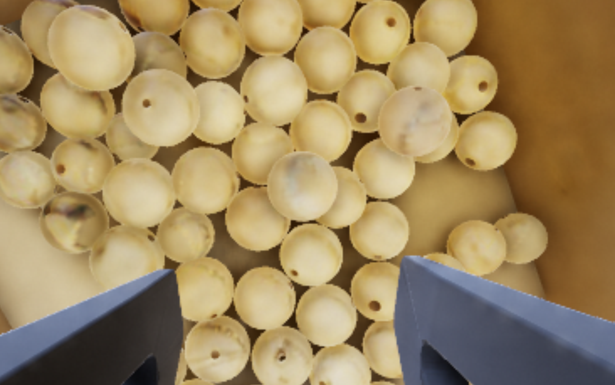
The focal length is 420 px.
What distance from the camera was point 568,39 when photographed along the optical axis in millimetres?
175

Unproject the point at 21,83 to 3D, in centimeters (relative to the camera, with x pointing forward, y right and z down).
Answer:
(17.0, -11.7, -4.4)

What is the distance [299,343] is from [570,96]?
156mm

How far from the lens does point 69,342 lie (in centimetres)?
3.6

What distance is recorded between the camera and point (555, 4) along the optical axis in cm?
17.5

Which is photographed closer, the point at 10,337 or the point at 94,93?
the point at 10,337

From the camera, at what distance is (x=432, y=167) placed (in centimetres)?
22.9

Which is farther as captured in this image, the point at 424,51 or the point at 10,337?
the point at 424,51

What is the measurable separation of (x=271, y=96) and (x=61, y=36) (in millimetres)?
79

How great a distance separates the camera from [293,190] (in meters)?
0.164

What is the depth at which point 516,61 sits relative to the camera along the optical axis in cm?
20.4

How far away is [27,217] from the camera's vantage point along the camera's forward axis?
0.183 meters

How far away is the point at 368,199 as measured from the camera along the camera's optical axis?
0.724 feet

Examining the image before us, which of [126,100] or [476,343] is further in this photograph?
[126,100]

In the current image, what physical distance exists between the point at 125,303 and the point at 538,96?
20.4 centimetres

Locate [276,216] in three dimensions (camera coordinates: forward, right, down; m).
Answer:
(0.181, -0.014, 0.011)

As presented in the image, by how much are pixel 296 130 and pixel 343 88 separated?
3.1 centimetres

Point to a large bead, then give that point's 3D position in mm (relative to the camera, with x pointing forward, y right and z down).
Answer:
(289, 375), at (180, -8, 81)
